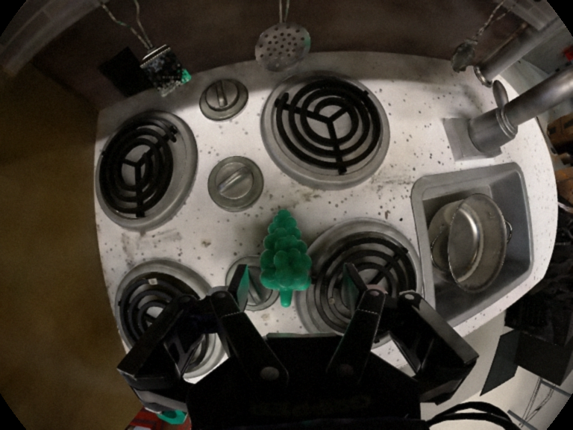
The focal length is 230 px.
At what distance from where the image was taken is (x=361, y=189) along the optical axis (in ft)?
0.717

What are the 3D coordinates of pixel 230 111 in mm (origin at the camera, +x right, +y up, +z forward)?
(-57, 105, 216)

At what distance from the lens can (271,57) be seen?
0.156 meters

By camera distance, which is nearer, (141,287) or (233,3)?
(233,3)

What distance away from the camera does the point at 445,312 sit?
0.227 m

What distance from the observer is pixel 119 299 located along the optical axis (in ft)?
0.629

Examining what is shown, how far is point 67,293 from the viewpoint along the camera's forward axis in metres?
0.141

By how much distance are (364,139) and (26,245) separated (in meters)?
0.322

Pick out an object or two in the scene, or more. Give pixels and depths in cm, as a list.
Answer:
- stove knob (232, 180): 19.5 cm
- faucet (516, 110): 9.4 cm
- hanging metal utensil (259, 42): 13.7 cm
- silver pot (464, 222): 28.7 cm

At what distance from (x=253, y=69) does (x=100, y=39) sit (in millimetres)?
171

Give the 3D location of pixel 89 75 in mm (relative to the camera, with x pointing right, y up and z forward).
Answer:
(-215, 151, 155)

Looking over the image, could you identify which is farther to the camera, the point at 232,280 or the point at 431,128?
the point at 431,128

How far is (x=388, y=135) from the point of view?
0.213 m

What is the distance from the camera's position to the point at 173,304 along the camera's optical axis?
100 mm

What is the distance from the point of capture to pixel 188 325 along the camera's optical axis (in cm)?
10.2

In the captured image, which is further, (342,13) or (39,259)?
(342,13)

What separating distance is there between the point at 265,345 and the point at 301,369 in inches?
0.61

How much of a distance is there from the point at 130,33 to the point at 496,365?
1836 mm
